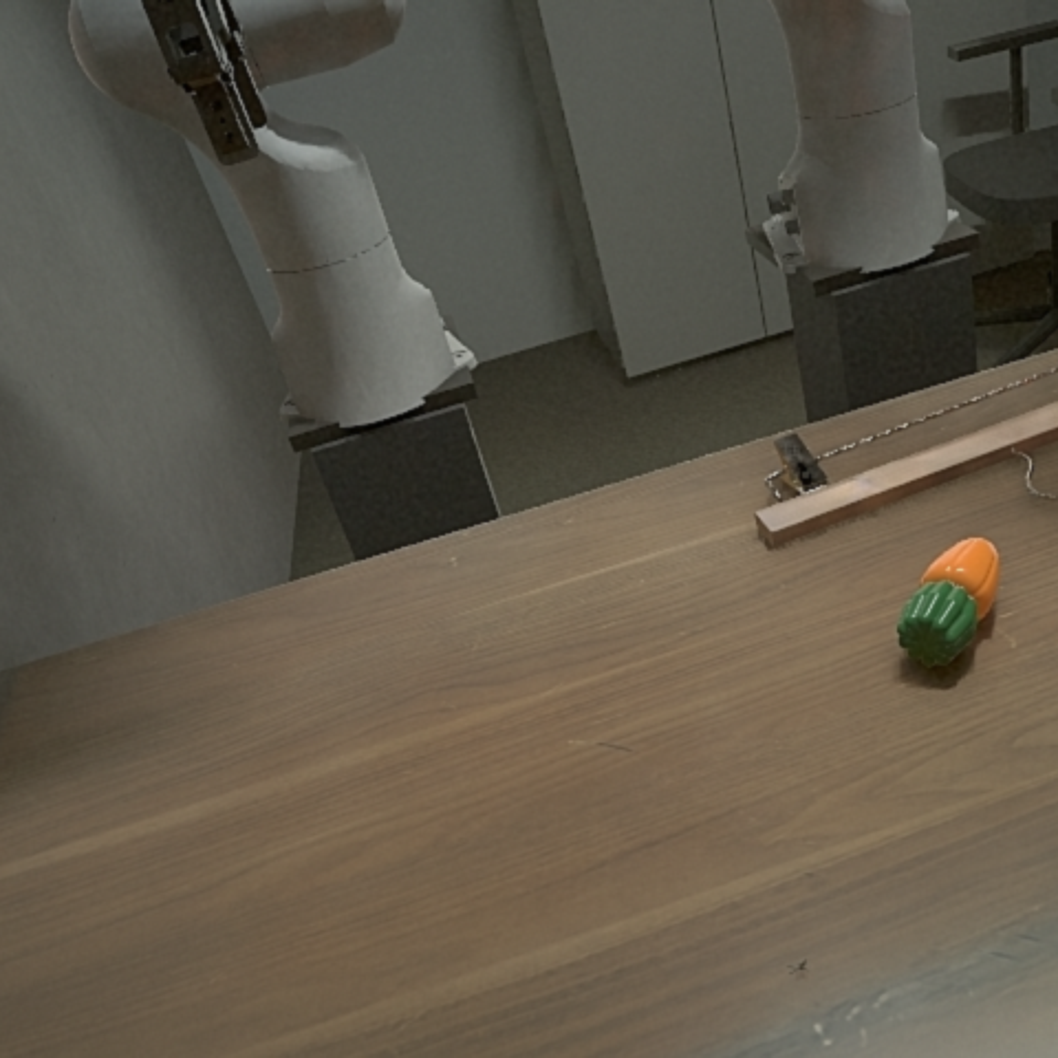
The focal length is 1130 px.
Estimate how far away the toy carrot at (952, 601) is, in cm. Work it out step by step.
Actual size ≈ 3.6 cm
Edges: (921, 581), (980, 619)
Size in pixels = √((980 - 921)² + (619 - 581)²) = 70 px
Depth = focal length · actual size / size in pixels = 1130 · 3.6 / 70 = 58.1 cm
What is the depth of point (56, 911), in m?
0.580
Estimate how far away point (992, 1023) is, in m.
0.427
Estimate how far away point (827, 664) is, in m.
0.619
